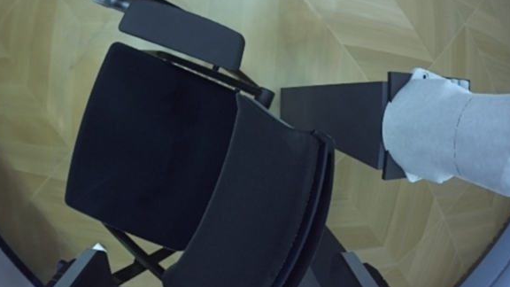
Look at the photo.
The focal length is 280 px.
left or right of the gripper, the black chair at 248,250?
Right
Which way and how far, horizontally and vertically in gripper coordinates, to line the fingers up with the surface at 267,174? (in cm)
5.8 cm right and 5.7 cm down
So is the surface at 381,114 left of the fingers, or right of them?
Right
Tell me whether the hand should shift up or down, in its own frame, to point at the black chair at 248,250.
Down
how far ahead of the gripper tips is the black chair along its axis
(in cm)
27.0 cm
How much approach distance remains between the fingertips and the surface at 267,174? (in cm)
28.8 cm
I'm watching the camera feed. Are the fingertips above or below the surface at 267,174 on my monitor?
Below
